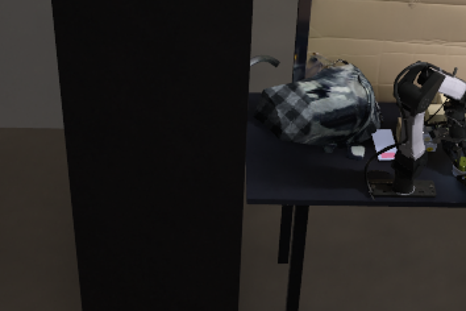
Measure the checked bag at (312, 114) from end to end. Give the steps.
True span ≈ 35.7 cm
Opposite edges: (272, 131), (373, 91)
Apparent span = √((373 - 272)² + (131 - 91)²) = 109 px
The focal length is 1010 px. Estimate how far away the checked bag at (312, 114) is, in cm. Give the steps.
Distance from the camera = focal length × true span / apparent span = 1010 × 35.7 / 109 = 330.8 cm
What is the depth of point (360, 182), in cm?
308.5
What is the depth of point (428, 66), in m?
2.79
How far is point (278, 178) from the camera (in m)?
3.08
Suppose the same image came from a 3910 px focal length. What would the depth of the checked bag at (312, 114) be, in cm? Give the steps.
Distance from the camera = focal length × true span / apparent span = 3910 × 35.7 / 109 = 1280.6 cm
